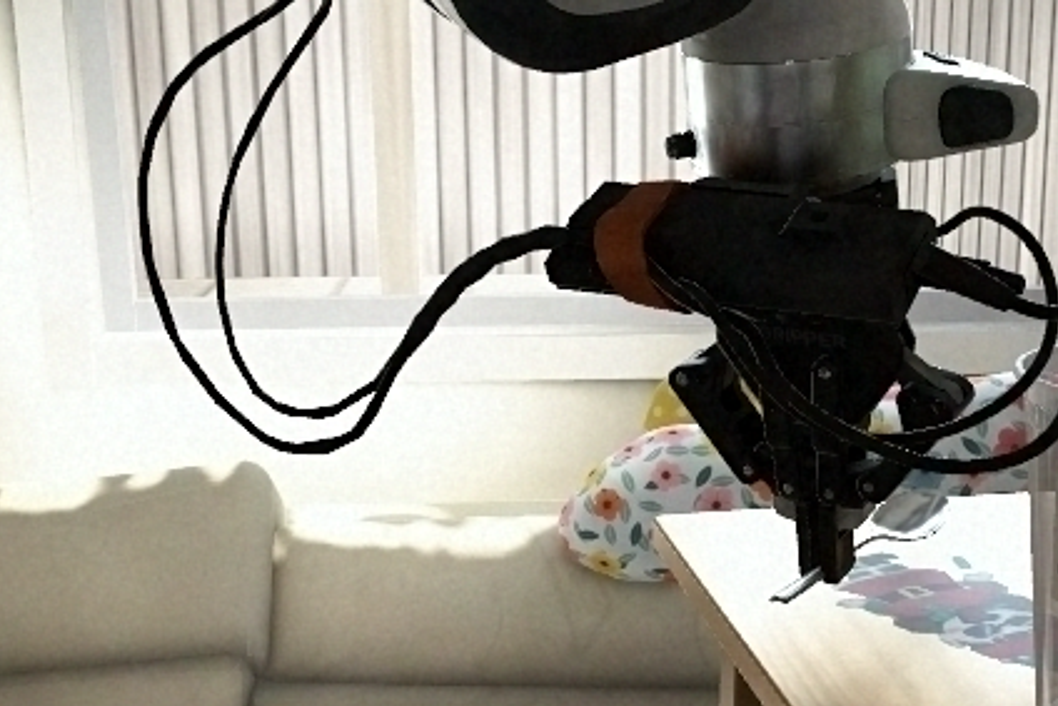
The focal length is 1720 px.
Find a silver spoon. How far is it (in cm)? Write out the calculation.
Location: (899, 522)
Opposite edges: (870, 522), (950, 509)
Size in the image = sqrt((950 - 870)**2 + (522 - 509)**2) = 81 px
True size ~ 3.9 cm
Depth = focal length * true size / size in the image = 1720 * 3.9 / 81 = 82.8 cm
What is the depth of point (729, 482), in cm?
195.2
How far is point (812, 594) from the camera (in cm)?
79.9
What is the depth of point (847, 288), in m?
0.569
